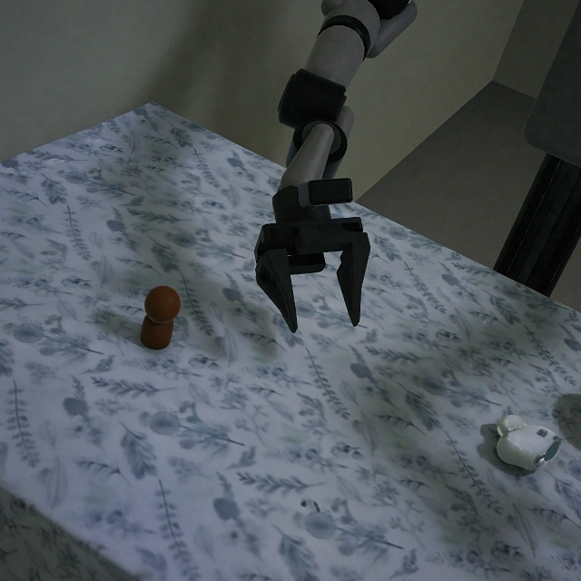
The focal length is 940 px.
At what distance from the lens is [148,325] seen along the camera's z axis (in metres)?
0.930

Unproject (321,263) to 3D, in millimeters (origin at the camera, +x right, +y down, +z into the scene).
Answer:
(32, -27, 961)

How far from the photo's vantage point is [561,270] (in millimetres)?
1494

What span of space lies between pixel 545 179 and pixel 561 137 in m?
0.161

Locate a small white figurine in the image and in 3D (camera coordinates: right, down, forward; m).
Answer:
[518, 447], at (0.223, 0.153, 0.917)

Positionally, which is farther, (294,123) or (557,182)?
(557,182)

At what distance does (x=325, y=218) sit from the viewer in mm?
941

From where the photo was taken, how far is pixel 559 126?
1265mm

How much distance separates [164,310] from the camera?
0.912 meters

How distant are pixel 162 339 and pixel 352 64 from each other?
0.394 m

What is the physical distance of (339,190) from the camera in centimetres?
85.9

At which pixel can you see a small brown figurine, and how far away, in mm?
(157, 304), 911 mm

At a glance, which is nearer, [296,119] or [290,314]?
[290,314]

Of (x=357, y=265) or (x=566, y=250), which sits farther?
(x=566, y=250)

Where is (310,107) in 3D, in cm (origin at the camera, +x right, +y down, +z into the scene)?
(2.1, -19.3, 99.3)

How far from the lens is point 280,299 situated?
0.934 m

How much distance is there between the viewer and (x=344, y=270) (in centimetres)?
95.1

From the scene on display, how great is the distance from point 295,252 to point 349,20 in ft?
1.069

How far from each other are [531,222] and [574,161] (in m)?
0.213
